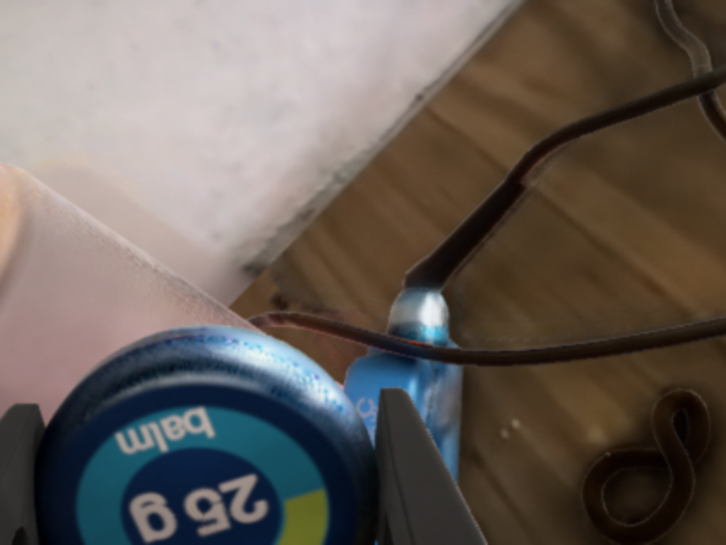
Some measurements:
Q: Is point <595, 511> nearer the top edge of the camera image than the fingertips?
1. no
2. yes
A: 1
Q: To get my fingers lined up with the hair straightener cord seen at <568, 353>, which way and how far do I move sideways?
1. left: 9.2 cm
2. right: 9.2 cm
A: 2
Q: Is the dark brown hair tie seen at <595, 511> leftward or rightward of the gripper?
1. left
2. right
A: 2
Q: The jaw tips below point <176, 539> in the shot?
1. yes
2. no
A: 2
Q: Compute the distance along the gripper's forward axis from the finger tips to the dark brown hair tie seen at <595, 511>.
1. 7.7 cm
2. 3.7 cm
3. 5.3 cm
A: 1
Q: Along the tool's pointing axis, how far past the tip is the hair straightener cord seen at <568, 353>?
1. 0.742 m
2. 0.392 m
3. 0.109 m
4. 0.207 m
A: 3
